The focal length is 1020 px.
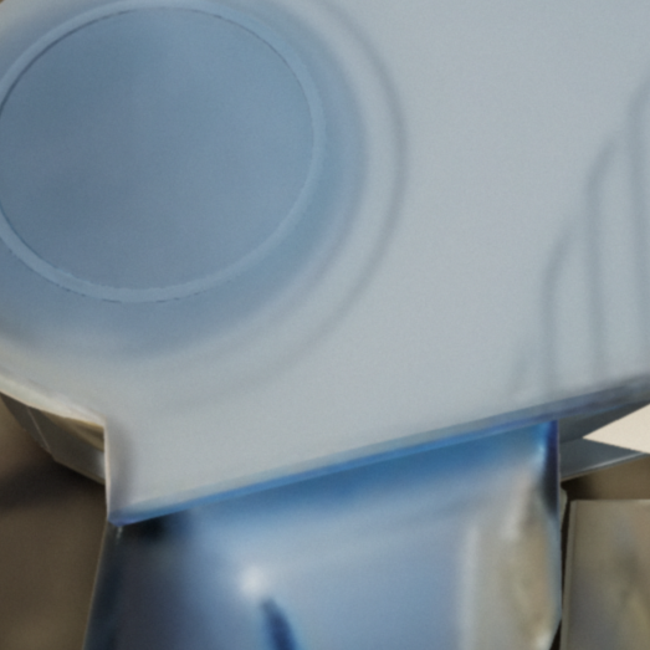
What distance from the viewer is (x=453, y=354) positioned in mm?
113

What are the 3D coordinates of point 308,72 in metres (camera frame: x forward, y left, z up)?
(0.126, 0.002, 0.031)

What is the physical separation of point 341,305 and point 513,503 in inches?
1.17

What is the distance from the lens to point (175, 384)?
11.2cm

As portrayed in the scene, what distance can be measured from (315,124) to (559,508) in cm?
5.3

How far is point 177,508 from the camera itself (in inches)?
4.33

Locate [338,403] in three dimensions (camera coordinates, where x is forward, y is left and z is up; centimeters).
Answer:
(11.1, -0.1, -0.9)

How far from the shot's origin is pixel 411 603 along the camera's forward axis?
4.43 inches

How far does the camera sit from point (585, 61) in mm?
127

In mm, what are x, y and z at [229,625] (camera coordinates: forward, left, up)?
(112, 11, -33)

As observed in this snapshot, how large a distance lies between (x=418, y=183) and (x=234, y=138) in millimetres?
23

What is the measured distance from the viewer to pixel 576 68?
0.414 ft

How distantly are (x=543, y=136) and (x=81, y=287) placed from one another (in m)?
0.057

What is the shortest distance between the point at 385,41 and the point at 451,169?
2.0cm

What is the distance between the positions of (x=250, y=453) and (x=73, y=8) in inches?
2.49

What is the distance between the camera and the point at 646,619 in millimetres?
123

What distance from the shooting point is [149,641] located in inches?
4.36

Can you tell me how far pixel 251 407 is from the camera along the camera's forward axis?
111mm
